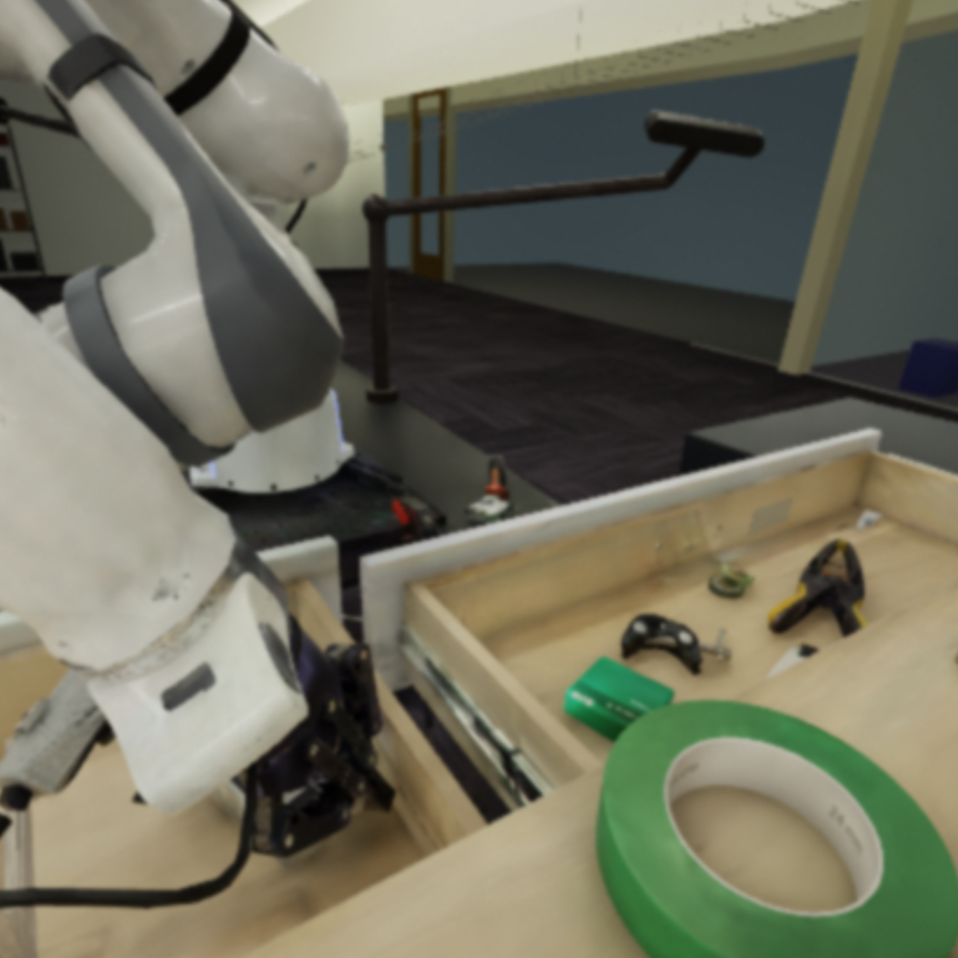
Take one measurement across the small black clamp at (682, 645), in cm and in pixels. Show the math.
Real span ~ 9.5 cm
Endpoints: (623, 633), (731, 656)
Span in the image = sqrt((731 - 623)**2 + (656 - 633)**2) = 110 px
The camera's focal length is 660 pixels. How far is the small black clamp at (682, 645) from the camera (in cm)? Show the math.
Distance from the camera = focal length * real span / span in the image = 660 * 9.5 / 110 = 57.0 cm
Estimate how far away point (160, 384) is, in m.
0.286
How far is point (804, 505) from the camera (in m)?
0.849
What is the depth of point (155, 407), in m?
0.285
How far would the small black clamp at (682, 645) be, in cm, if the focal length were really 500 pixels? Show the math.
Distance from the camera = focal length * real span / span in the image = 500 * 9.5 / 110 = 43.2 cm
